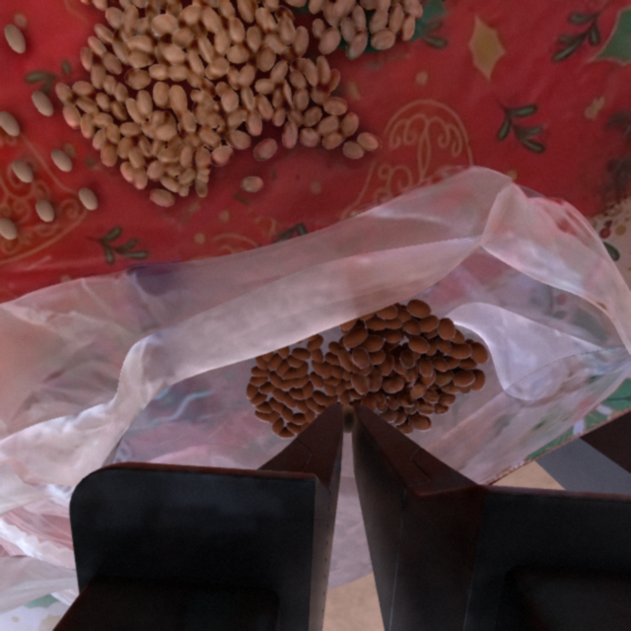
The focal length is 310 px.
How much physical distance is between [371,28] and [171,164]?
9.7 centimetres

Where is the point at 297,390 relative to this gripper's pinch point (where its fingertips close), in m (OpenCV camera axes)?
(-0.019, 0.000, 0.040)

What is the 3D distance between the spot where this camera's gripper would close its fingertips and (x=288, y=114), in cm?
12.3

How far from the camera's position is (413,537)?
51 mm

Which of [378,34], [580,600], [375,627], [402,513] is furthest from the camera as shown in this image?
[375,627]

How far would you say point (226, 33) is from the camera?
0.121 metres

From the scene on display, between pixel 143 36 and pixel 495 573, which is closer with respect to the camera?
pixel 495 573

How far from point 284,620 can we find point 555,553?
1.29 inches

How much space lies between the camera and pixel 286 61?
124 millimetres

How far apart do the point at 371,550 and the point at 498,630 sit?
0.146 feet

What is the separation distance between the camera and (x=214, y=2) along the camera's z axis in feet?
0.392

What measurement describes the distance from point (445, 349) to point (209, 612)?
0.417 ft

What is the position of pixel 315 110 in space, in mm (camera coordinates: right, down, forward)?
(0, -84, 125)

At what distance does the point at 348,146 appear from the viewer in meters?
0.127

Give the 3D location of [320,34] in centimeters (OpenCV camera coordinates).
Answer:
(0.2, -11.1, 12.1)

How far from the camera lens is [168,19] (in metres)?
0.119

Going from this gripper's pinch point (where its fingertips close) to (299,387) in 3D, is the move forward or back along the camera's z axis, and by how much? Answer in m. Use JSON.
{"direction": "forward", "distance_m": 0.041}

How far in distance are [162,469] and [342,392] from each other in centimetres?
11.8

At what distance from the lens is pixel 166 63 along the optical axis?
12.4cm

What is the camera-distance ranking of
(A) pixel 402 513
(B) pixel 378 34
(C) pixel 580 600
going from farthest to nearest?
(B) pixel 378 34
(A) pixel 402 513
(C) pixel 580 600

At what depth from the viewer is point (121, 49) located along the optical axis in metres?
0.122

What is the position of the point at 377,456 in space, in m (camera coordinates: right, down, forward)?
(0.014, 0.033, 0.072)

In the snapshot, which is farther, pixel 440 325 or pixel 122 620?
pixel 440 325

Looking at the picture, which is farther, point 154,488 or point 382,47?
point 382,47

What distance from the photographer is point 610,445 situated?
37.0 cm

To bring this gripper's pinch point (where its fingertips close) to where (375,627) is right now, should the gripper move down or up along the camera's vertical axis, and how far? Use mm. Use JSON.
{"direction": "down", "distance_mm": 1133}

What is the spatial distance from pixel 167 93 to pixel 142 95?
10 mm
